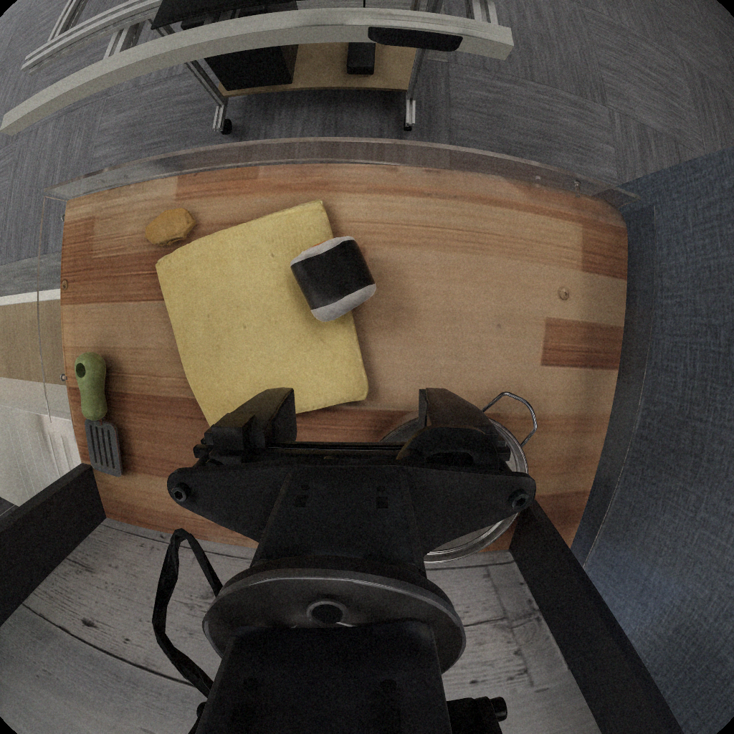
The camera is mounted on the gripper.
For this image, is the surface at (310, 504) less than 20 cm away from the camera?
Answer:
yep
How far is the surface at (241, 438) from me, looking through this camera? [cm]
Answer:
around 9.7 cm
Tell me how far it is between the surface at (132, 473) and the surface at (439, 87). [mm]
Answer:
around 970 mm
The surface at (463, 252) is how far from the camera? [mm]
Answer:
around 182 mm
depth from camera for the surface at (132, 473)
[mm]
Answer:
around 209 mm
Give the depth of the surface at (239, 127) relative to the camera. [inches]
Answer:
around 26.9 in
